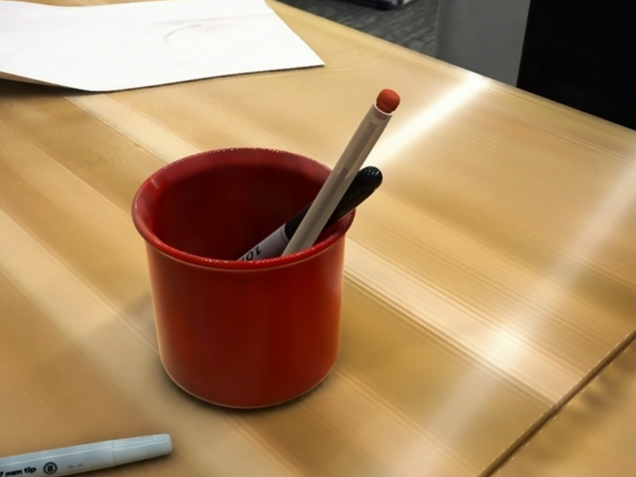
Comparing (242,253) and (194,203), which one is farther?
(242,253)

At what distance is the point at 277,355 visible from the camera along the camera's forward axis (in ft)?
0.985

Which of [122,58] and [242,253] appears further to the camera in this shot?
[122,58]

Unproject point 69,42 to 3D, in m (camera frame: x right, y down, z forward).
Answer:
(-0.217, -0.171, 0.660)

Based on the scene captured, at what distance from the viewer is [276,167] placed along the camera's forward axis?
1.104ft

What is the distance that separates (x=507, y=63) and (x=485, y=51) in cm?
14.8

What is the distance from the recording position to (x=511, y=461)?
30.1 cm

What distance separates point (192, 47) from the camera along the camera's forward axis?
66.0cm

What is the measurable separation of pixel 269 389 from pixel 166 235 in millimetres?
80

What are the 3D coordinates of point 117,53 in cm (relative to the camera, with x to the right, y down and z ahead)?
(-17.1, -15.8, 64.4)

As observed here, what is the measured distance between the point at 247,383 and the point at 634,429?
0.532 feet

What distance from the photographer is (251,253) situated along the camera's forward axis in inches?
12.48

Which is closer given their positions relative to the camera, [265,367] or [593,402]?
[265,367]

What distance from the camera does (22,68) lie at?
59.7 cm

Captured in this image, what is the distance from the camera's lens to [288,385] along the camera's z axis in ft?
1.025

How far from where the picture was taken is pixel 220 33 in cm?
69.1
